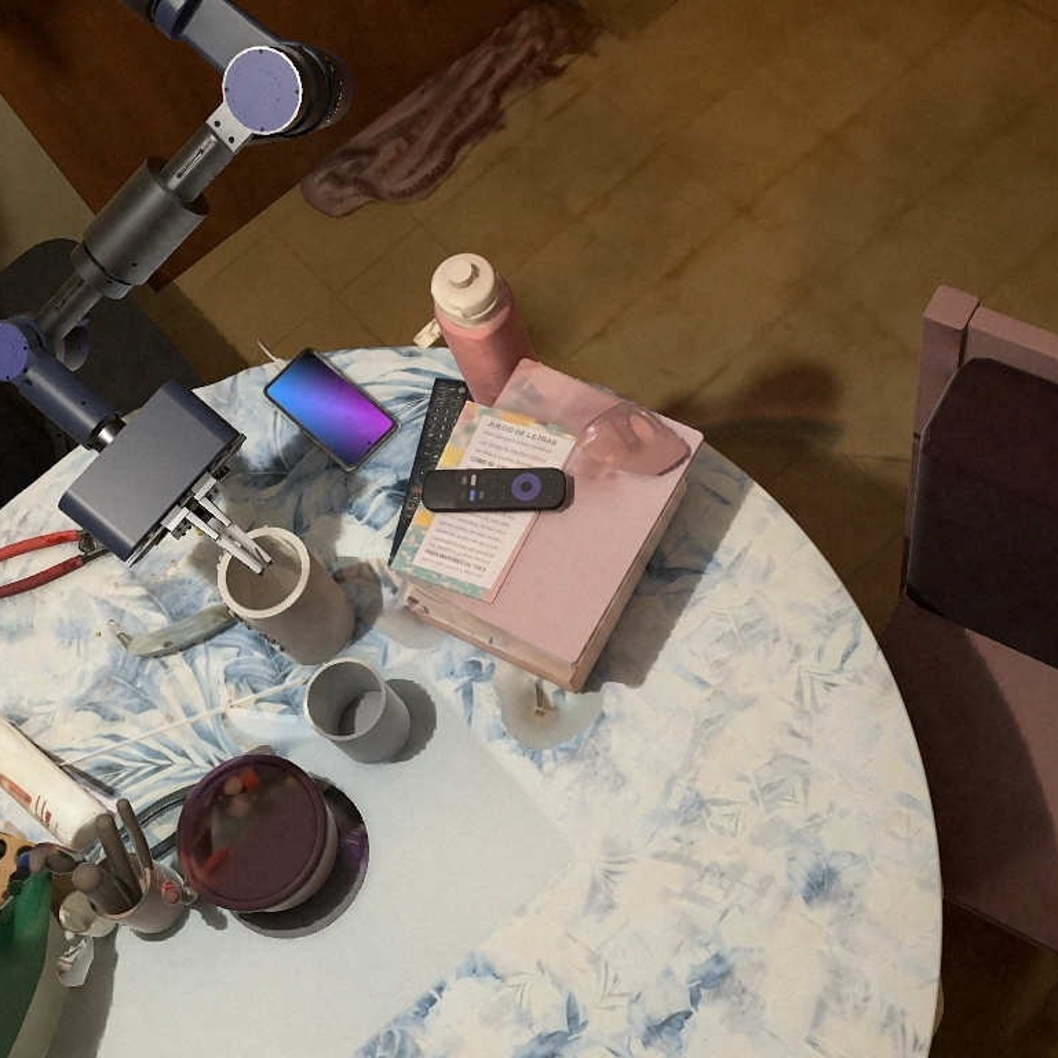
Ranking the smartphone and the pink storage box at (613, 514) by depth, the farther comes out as the smartphone.
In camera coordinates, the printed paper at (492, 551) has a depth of 4.9 feet.
